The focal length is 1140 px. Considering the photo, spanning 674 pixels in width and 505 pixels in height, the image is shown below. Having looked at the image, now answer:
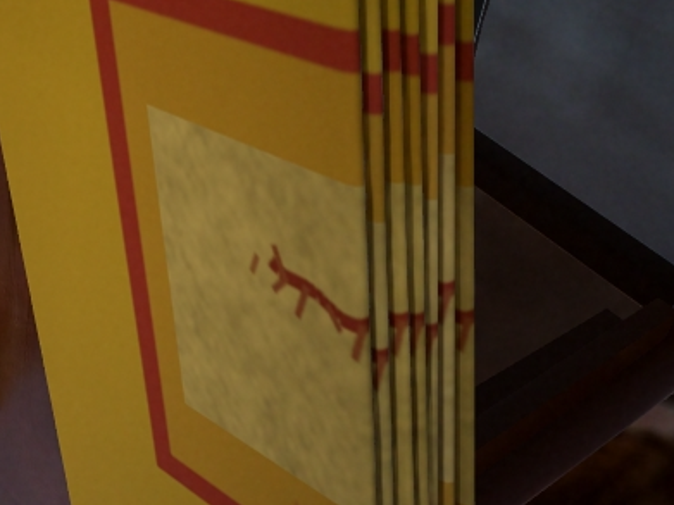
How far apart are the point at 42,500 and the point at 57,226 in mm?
172

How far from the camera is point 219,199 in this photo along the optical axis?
20.6 centimetres

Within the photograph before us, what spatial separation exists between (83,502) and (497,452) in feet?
0.685

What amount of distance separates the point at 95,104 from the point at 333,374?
0.244 ft

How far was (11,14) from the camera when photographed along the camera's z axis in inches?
9.44

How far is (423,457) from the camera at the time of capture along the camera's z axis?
8.21 inches

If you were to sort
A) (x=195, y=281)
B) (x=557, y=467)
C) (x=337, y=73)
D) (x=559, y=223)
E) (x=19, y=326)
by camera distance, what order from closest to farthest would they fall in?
(x=337, y=73) < (x=195, y=281) < (x=19, y=326) < (x=557, y=467) < (x=559, y=223)

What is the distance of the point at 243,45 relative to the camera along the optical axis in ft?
0.605

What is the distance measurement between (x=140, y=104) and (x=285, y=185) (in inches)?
1.61

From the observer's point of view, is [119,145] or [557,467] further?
[557,467]

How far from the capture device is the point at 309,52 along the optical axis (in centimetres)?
17.3

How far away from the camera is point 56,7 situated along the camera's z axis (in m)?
0.225

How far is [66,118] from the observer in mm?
238

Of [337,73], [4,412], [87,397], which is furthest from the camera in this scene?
[4,412]

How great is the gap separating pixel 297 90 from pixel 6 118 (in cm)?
10.5

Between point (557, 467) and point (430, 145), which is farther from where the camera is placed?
point (557, 467)

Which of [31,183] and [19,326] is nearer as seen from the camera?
[31,183]

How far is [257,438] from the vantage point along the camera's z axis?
8.94 inches

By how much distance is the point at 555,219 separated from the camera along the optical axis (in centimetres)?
64.0

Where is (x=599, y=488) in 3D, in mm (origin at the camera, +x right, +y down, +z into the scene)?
(133, 120, 577)

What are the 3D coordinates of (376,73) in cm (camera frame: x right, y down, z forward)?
(0.6, -2.7, 17.0)

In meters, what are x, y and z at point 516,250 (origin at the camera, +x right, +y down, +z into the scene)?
(0.114, -0.001, 0.724)

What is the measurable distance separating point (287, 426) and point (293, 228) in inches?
1.76
